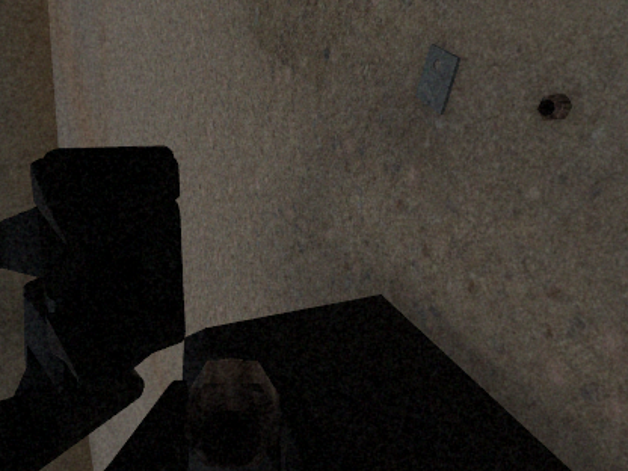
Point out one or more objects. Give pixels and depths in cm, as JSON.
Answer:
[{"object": "grey plate", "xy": [443, 65], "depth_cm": 50.2}]

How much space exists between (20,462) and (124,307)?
1.130 ft

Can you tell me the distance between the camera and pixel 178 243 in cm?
24.0

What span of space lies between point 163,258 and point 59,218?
78 mm

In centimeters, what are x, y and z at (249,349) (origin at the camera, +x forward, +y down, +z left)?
(44.5, 10.3, 6.3)

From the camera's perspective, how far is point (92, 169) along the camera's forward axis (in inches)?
8.40

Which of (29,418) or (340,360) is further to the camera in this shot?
(29,418)

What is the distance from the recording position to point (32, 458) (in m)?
0.46

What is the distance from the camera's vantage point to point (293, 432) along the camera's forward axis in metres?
0.08

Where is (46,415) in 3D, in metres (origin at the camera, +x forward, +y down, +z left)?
(0.475, 0.187, 0.281)

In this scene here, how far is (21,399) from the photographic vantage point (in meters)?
0.49

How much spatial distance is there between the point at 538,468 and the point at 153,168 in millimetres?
358

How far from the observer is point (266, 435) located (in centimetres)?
9.7

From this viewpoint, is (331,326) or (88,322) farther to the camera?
(331,326)

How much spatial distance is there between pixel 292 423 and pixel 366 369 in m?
0.38

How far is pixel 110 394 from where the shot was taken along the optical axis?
49.1 centimetres

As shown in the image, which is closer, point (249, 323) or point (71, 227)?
point (71, 227)

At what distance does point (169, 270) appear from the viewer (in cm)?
24.2
